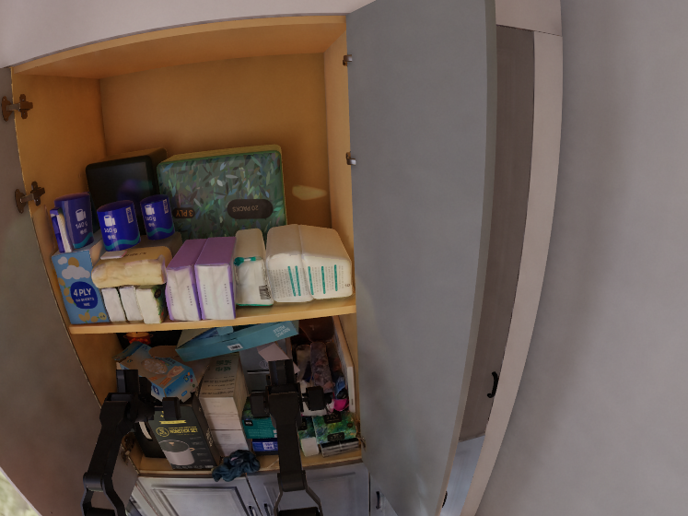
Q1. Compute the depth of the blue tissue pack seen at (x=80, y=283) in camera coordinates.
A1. 851 mm

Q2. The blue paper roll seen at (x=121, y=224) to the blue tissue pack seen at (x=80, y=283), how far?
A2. 194 mm

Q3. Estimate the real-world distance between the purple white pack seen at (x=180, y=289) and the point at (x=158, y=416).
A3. 471 mm

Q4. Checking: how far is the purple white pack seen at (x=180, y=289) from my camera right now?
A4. 876 mm

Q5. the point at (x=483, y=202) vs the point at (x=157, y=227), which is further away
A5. the point at (x=157, y=227)

